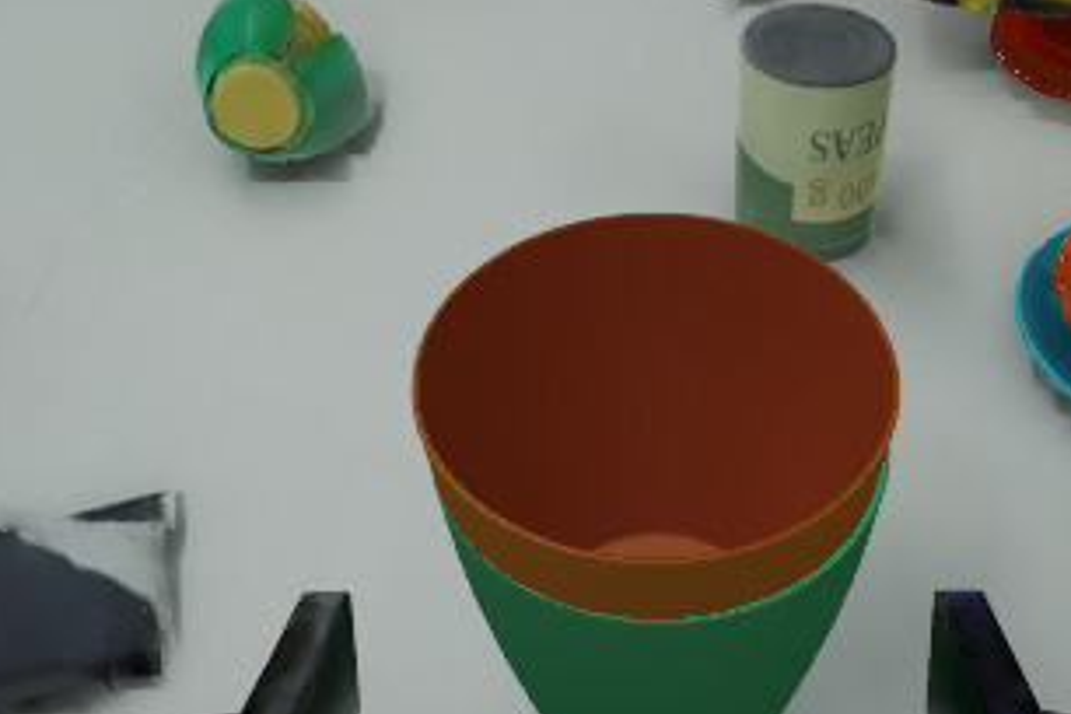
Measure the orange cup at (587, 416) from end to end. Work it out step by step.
Actual size ≈ 7.8 cm
Opposite edges: (413, 416), (899, 416)
Apparent size = 899 − 413 = 486 px
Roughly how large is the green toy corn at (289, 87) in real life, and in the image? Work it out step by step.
Actual size ≈ 5.5 cm
Opposite edges: (203, 34), (359, 131)
Apparent size = √((359 − 203)² + (131 − 34)²) = 184 px
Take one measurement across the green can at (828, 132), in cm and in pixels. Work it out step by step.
Actual size ≈ 4.2 cm
Opposite edges: (735, 128), (884, 135)
Apparent size = √((884 − 735)² + (135 − 128)²) = 149 px
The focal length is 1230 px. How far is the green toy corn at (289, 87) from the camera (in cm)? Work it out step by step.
Distance from the camera = focal length × actual size / apparent size = 1230 × 5.5 / 184 = 36.8 cm
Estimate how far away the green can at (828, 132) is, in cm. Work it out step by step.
Distance from the camera = focal length × actual size / apparent size = 1230 × 4.2 / 149 = 34.7 cm
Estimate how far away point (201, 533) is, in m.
0.290
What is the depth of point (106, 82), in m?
0.435
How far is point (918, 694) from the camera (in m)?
0.259
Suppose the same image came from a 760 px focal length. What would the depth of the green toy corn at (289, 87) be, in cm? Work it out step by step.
Distance from the camera = focal length × actual size / apparent size = 760 × 5.5 / 184 = 22.7 cm
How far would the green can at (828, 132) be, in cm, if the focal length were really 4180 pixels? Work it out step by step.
Distance from the camera = focal length × actual size / apparent size = 4180 × 4.2 / 149 = 117.8 cm
